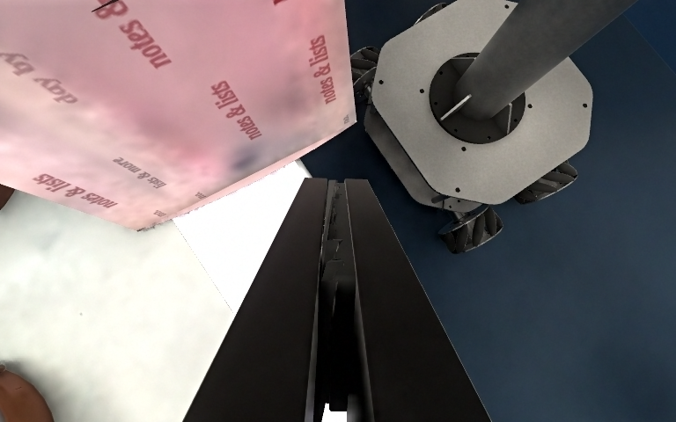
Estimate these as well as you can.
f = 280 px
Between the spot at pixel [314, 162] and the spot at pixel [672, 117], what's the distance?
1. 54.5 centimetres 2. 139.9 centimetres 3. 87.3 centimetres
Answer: 2.
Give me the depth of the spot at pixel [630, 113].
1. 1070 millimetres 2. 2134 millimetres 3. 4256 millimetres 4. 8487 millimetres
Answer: 1.
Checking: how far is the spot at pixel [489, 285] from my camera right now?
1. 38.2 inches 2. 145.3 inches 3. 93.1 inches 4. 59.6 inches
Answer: 1.
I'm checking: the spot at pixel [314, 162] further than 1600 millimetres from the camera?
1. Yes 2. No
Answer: 2.
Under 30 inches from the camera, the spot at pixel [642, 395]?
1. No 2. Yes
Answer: 1.
